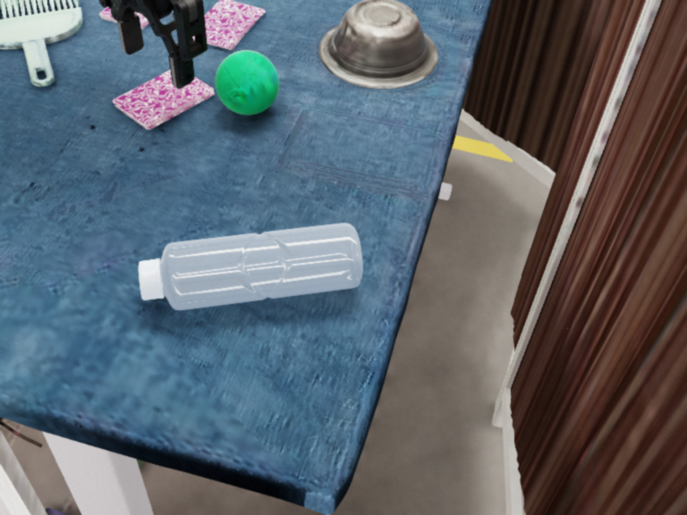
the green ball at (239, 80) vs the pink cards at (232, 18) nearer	The green ball.
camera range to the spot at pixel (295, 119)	82.2 cm.
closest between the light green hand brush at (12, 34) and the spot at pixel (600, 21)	The light green hand brush at (12, 34).
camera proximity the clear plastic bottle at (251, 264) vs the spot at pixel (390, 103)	The clear plastic bottle at (251, 264).
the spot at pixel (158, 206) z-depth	73.0 cm.
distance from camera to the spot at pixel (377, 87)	86.2 cm.
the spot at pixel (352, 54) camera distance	86.4 cm.
